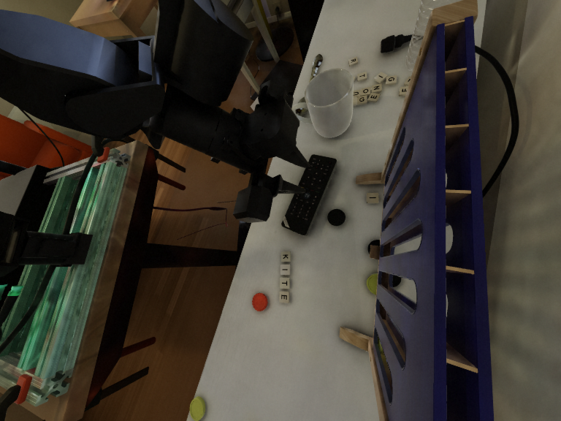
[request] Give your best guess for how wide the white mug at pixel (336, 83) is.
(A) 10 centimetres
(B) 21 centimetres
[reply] A
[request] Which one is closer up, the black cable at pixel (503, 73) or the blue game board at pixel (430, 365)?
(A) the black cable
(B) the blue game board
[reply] B
